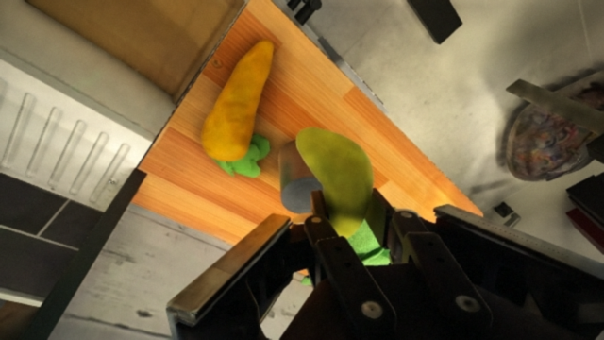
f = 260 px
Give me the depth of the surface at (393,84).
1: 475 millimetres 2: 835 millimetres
2

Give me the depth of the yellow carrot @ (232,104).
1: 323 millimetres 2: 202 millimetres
2

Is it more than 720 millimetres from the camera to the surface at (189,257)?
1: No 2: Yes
1

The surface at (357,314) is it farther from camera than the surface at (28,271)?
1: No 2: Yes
1

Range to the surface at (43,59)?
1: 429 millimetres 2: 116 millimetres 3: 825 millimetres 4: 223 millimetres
4

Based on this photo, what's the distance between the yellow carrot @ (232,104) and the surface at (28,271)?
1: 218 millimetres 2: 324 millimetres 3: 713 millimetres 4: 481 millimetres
1

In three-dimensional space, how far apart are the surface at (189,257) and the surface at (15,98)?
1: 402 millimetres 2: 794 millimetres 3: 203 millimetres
3

